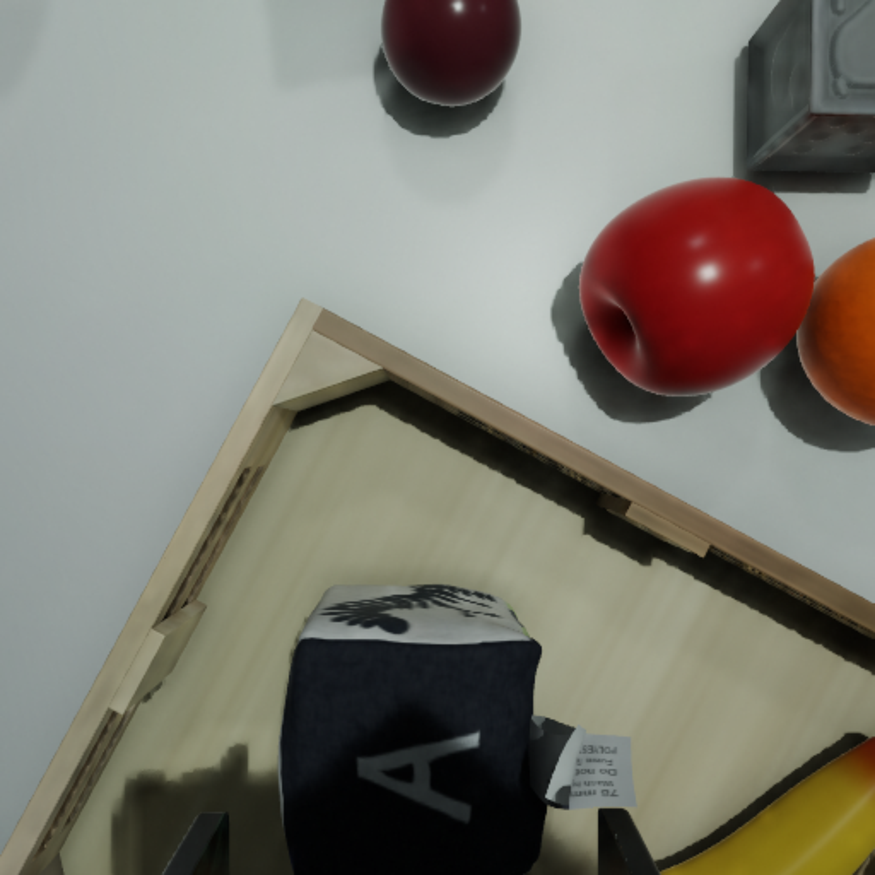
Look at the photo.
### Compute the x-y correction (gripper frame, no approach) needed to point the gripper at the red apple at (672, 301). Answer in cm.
7.9 right, then 14.0 up

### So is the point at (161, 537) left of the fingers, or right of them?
left

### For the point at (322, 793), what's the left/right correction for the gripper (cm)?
2.9 left

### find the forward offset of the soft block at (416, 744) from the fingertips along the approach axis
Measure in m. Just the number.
0.037

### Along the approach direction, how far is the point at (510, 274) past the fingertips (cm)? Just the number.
12.3

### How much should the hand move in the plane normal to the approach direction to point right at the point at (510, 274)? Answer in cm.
3.5 right, then 16.5 up

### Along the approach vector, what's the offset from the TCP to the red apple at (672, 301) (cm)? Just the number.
5.0

